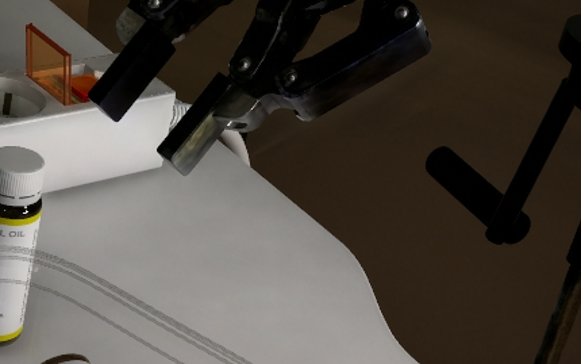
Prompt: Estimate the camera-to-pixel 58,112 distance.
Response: 75.3 cm.

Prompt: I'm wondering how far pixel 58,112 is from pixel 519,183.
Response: 38.4 cm.

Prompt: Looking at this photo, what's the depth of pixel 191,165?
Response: 64.6 cm.

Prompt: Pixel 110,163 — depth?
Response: 78.9 cm.

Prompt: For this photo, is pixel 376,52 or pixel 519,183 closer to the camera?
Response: Pixel 376,52.

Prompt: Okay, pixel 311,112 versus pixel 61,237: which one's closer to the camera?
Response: Pixel 311,112.

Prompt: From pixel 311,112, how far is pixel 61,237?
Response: 15.7 cm.

